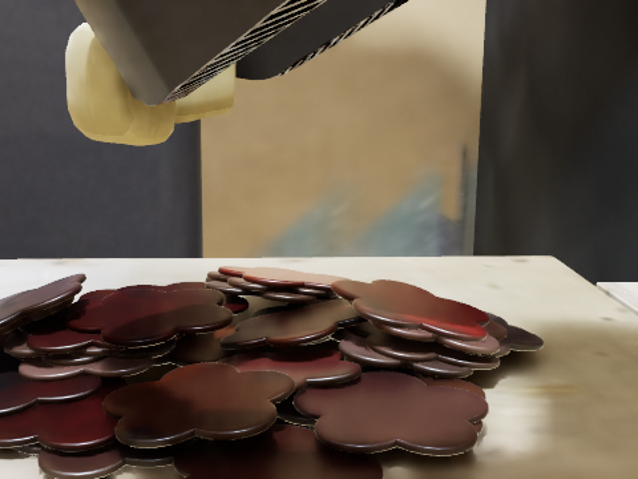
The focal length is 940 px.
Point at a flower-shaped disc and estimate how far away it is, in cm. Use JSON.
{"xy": [398, 421], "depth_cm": 19.3}
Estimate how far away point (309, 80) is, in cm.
92.2
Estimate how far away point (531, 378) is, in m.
0.23
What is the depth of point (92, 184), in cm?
45.5
